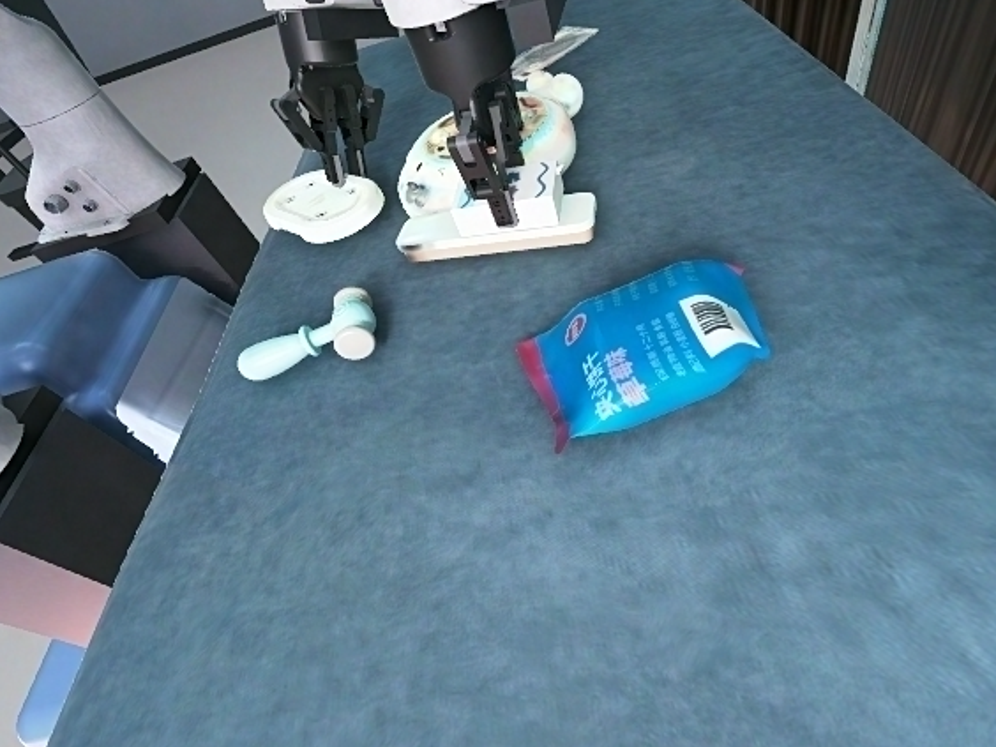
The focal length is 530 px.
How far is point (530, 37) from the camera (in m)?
0.350
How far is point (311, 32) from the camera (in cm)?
49.7
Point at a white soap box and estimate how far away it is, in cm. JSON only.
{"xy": [537, 196], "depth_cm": 46.2}
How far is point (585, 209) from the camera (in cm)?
48.6
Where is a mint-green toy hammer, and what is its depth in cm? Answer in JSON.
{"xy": [258, 366], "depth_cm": 46.2}
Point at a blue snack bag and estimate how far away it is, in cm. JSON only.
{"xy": [613, 347], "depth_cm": 34.7}
